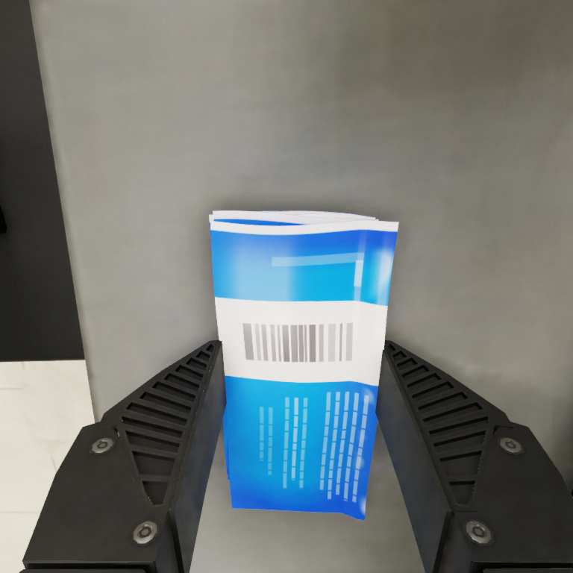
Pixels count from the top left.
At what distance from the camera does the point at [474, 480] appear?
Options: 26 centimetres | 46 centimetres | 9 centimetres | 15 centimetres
9 centimetres
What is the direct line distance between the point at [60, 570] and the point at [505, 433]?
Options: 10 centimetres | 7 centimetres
10 centimetres
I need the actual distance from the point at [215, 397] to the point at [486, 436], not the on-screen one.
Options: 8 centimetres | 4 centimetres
8 centimetres
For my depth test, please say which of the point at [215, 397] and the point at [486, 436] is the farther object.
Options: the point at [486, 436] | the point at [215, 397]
the point at [215, 397]
